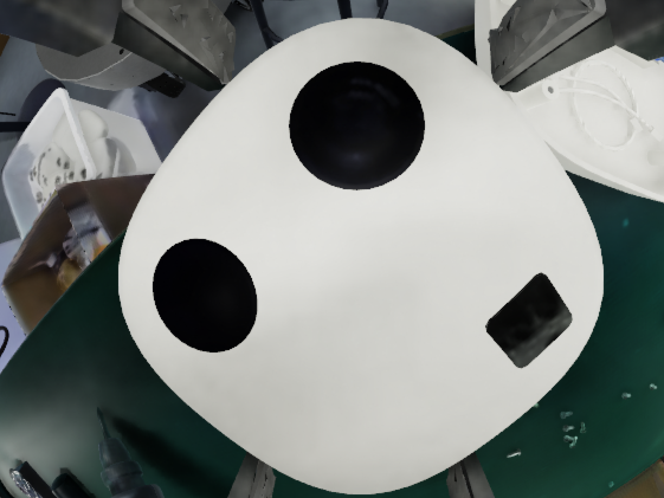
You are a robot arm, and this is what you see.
Prompt: Checking: how far is the white housing cover seen at (324, 334) from my camera right now (metres)? A rough figure will do.
Response: 0.06

Prompt: Tell me if the point at (101, 280) is nearer to the camera than 0.2 m. Answer yes or no.
Response: yes

Prompt: Range to the point at (180, 128) (metres)? A rough figure will do.
Response: 0.85

Prompt: In three-dimensional space, how far apart are the white housing cover seen at (324, 334) and the point at (484, 310) (metres)? A rough figure will do.
Response: 0.03

Prompt: Find the depth of the point at (237, 270). Report lengths in metres. A rough figure will do.
Response: 0.06

Prompt: depth of the point at (296, 336)
Report lengths in metres. A rough figure will do.
Response: 0.07

Prompt: Say whether the point at (489, 262) is located less than 0.079 m from the camera that shot this. Answer yes or no.
Response: yes

